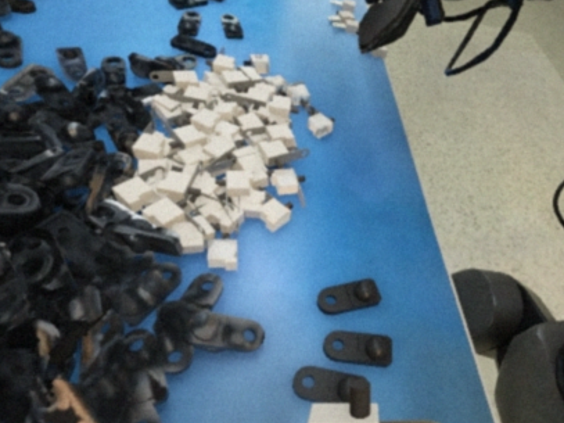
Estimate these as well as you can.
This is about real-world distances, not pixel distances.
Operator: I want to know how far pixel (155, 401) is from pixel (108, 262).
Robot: 8.4cm.
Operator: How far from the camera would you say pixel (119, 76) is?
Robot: 38.3cm.
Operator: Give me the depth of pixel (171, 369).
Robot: 22.0cm.
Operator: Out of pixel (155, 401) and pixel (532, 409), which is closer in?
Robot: Pixel (155, 401).
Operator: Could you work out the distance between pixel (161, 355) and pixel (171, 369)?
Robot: 1.0cm.
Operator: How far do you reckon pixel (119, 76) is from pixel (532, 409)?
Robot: 45.4cm.
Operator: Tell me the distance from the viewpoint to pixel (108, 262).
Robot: 24.6cm.
